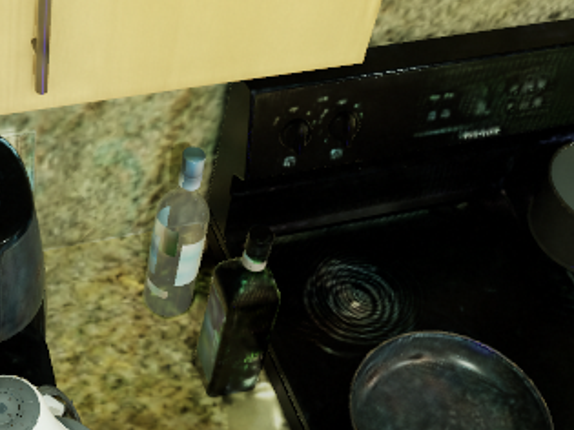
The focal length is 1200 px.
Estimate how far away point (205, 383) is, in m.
1.68
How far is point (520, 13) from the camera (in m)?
1.79
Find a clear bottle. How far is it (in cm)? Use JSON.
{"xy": [179, 277], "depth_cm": 169.4}
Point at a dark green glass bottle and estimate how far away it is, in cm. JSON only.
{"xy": [235, 350], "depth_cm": 160.1}
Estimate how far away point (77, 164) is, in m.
1.71
